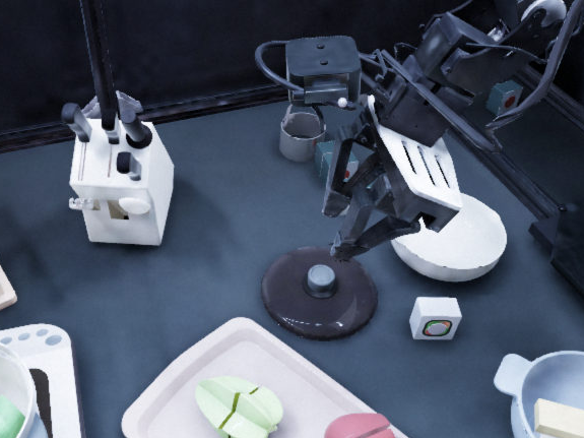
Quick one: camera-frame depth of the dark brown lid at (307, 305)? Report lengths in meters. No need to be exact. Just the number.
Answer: 0.57
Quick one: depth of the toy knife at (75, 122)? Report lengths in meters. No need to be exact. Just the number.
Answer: 0.50
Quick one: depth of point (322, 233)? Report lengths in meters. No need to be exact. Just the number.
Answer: 0.65
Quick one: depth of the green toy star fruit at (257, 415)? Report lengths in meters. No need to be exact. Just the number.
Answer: 0.45
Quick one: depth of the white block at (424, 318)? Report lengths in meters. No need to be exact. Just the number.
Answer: 0.54
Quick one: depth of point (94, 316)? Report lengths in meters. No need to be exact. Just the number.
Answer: 0.55
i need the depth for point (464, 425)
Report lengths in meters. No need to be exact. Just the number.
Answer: 0.51
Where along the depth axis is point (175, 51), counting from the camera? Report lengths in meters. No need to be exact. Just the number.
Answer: 0.74
